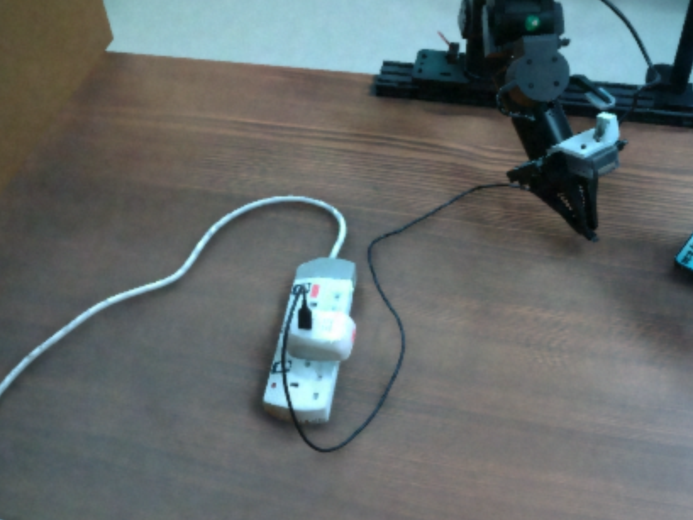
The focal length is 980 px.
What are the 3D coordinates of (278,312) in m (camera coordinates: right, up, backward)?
(-0.074, -0.057, -1.070)

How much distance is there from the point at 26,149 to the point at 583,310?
73.0 centimetres

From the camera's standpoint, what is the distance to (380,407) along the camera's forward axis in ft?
3.19

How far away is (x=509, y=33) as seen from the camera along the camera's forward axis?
107.0cm

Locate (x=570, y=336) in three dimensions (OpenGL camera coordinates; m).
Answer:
(0.237, -0.081, -1.029)

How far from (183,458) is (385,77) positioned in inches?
24.79

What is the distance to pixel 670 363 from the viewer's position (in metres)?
1.00

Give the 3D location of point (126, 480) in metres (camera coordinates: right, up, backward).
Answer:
(-0.207, -0.208, -0.928)

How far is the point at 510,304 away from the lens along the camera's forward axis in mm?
1065

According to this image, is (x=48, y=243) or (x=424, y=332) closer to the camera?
(x=424, y=332)

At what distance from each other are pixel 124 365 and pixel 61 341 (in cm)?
8.0

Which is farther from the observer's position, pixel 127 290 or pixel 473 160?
pixel 473 160

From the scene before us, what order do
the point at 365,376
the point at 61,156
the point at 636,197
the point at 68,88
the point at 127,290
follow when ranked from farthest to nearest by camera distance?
1. the point at 68,88
2. the point at 61,156
3. the point at 636,197
4. the point at 127,290
5. the point at 365,376

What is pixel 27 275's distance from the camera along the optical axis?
112.5 cm

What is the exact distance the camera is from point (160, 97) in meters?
1.36

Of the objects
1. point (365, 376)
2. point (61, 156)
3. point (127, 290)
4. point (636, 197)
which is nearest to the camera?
point (365, 376)

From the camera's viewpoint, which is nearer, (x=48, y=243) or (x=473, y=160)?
(x=48, y=243)

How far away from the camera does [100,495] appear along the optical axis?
0.92 metres

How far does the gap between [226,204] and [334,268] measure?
0.20m

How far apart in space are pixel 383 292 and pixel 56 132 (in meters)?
0.52

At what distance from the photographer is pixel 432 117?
130.5 cm

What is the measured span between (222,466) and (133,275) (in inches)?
11.26

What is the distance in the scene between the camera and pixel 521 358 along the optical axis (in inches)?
39.80
